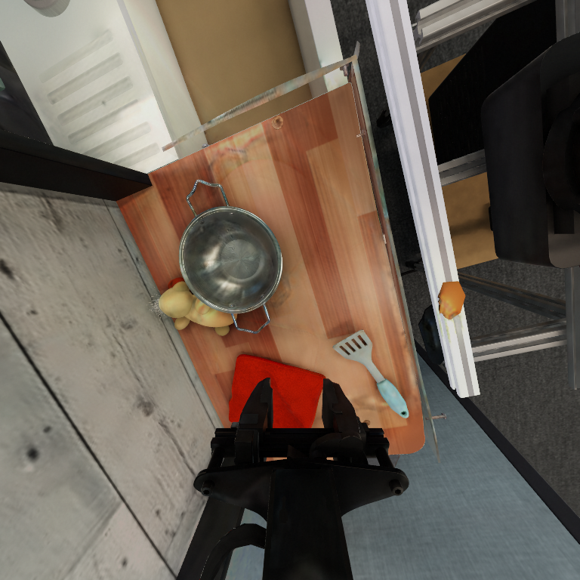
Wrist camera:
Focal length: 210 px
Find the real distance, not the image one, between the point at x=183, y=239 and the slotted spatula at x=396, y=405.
Approximately 27.4 centimetres.
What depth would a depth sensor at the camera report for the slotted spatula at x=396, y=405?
Roughly 22.9 centimetres.
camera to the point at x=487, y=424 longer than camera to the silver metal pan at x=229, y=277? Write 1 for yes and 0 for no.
1
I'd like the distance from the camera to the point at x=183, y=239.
Approximately 18.8 centimetres.
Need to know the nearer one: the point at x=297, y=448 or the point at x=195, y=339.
The point at x=297, y=448 sits closer.
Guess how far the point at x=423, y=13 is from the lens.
I'd estimate 17.0 centimetres.
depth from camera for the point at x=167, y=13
Somewhere near 25.0 centimetres.
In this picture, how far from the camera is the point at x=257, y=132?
Roughly 18.7 centimetres from the viewpoint.
